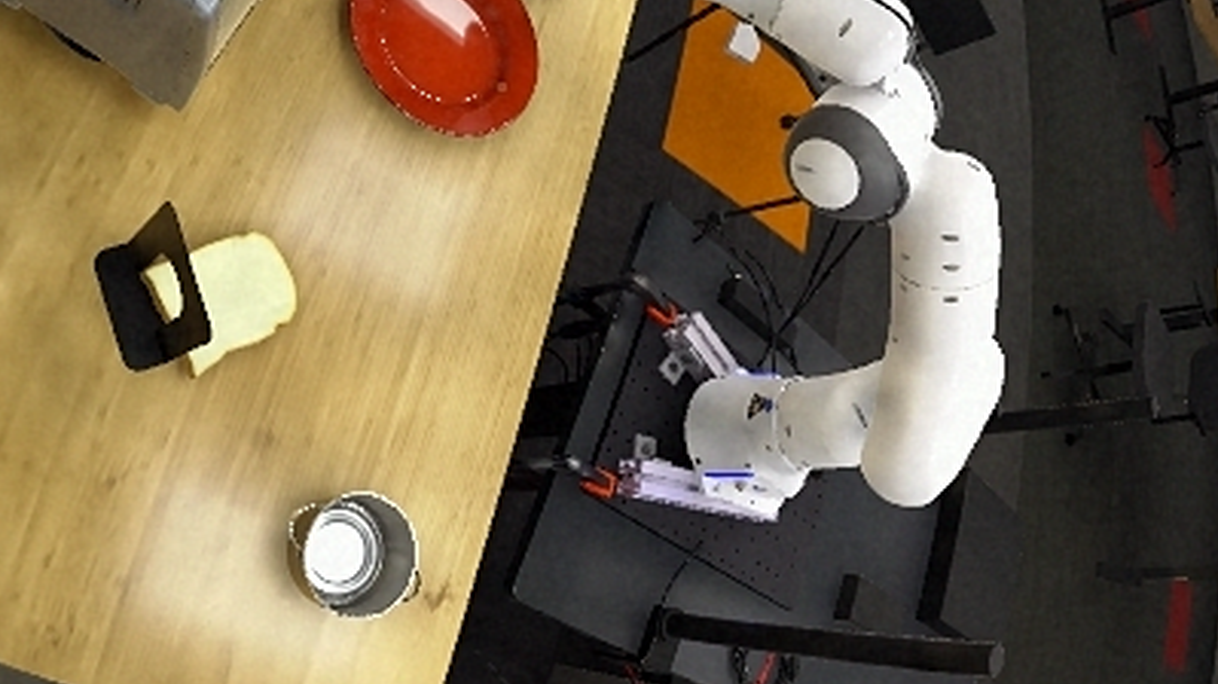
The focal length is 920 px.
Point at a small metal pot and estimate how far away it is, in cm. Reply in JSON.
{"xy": [364, 538], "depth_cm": 90.9}
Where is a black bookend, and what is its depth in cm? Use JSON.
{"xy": [138, 346], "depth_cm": 80.6}
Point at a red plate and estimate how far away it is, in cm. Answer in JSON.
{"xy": [438, 22], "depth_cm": 104.4}
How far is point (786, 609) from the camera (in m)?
1.332
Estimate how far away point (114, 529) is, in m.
0.771
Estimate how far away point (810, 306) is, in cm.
262.8
